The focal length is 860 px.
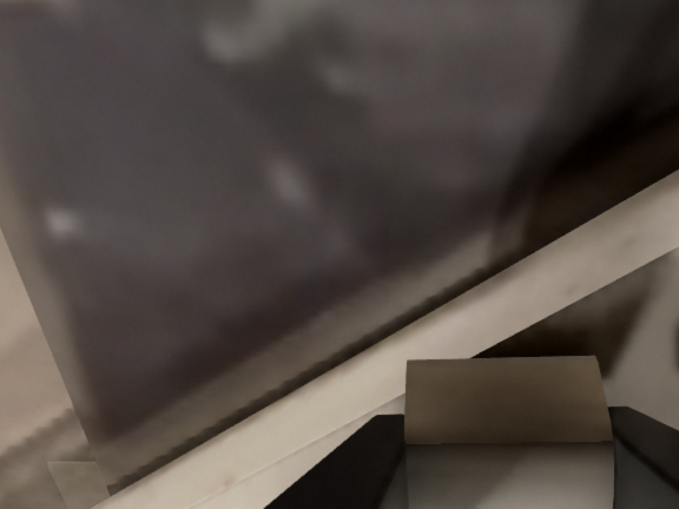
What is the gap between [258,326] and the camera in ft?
0.43

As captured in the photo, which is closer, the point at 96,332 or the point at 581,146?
the point at 581,146

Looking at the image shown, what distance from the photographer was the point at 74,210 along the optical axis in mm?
120

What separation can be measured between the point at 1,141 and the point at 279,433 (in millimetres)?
57

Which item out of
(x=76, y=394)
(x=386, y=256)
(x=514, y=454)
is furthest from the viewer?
(x=76, y=394)

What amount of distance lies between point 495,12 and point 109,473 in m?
0.11

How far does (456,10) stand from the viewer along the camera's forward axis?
0.319 feet

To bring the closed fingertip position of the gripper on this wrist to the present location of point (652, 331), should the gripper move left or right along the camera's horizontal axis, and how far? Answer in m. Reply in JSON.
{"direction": "right", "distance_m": 0.020}

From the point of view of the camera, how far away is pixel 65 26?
0.10 metres

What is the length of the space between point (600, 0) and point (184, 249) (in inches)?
2.51

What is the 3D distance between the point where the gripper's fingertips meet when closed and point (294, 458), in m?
0.03

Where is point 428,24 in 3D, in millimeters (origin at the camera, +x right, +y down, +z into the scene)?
(10, -26, 99)

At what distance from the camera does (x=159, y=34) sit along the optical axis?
0.336 ft

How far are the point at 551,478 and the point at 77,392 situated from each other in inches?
3.22

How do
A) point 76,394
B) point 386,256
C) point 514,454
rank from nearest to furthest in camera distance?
point 514,454 < point 386,256 < point 76,394

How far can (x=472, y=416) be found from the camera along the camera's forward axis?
0.320ft

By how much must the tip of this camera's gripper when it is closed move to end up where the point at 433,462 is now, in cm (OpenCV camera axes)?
(-0.9, -0.2, -1.3)

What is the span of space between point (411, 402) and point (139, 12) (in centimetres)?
5.5

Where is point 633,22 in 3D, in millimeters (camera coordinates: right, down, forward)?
(33, -26, 96)

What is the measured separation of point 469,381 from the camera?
102 mm

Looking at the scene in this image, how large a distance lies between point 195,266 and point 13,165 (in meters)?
0.03

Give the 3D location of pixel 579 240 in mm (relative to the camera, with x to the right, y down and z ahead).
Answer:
(31, -2, 111)

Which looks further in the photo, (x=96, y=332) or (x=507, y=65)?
(x=96, y=332)

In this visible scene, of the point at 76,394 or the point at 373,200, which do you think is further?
the point at 76,394

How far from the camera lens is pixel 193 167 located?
0.11 m

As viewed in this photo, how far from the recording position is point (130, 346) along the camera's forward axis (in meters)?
0.14
